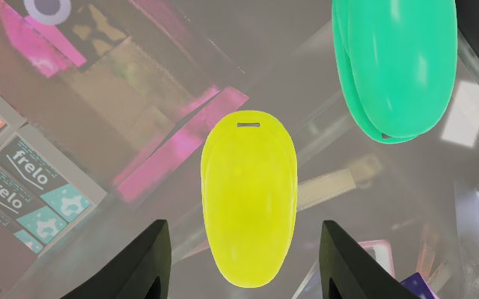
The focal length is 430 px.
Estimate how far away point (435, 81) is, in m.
0.11
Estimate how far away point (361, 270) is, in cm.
8.3
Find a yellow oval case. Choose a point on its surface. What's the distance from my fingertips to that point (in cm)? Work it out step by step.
Where the fingertips would meet: at (244, 236), depth ≈ 11.7 cm
Yellow oval case: at (251, 147), depth ≈ 12.0 cm
Forward = object depth - fingertip depth = 12.0 - 11.7 = 0.3 cm
Right of the fingertips ≈ 0.2 cm
Down from the fingertips ≈ -2.4 cm
Total distance = sqrt(forward^2 + right^2 + down^2) = sqrt(0.3^2 + 0.2^2 + (-2.4)^2) = 2.4 cm
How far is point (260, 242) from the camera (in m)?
0.12
